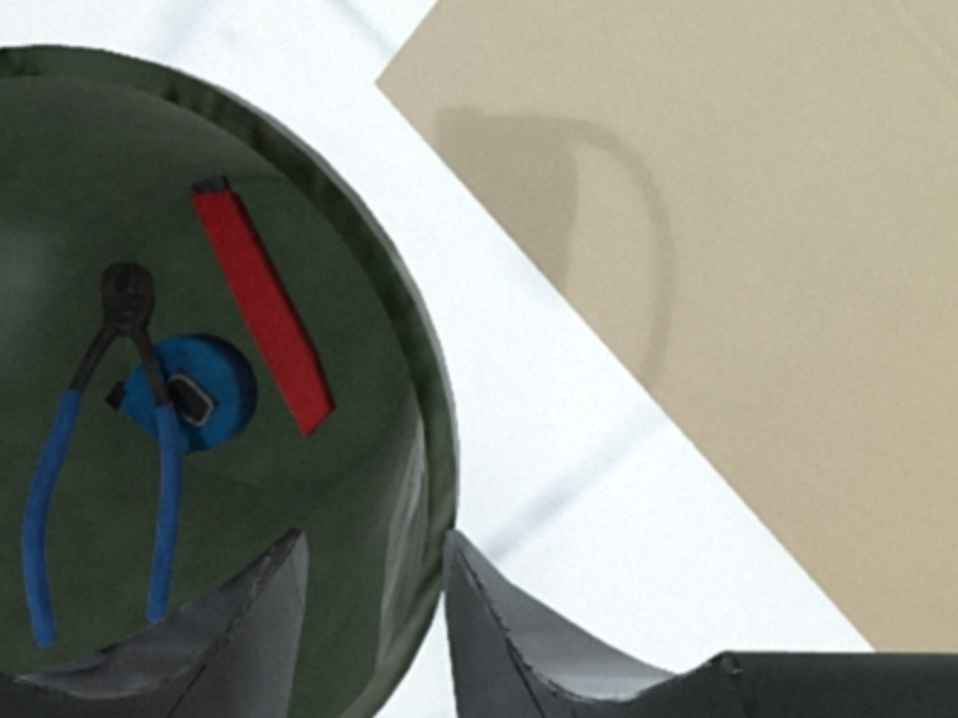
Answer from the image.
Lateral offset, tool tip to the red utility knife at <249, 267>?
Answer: 7.3 cm to the left
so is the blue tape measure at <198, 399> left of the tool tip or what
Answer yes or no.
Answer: Yes
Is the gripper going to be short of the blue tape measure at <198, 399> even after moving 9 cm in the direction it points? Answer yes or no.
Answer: Yes
